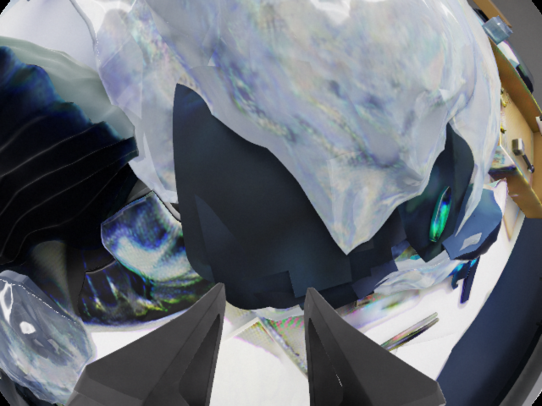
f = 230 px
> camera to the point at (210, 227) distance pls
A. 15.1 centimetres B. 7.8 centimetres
A. 15.1 centimetres
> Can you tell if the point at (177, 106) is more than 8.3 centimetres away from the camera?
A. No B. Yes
B. Yes
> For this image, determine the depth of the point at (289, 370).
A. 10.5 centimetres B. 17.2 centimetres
B. 17.2 centimetres
